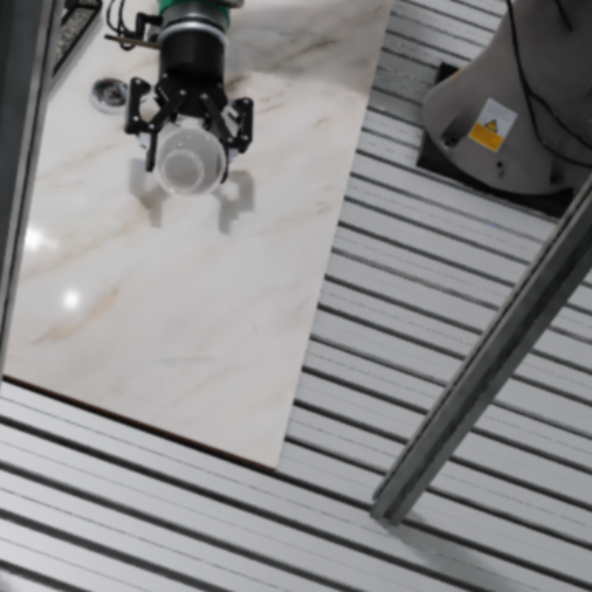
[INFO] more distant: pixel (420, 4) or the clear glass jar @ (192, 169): pixel (420, 4)
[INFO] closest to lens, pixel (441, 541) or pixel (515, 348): pixel (515, 348)
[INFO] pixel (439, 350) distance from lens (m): 1.29
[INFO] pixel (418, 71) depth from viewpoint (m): 1.57
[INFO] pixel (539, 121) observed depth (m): 1.39
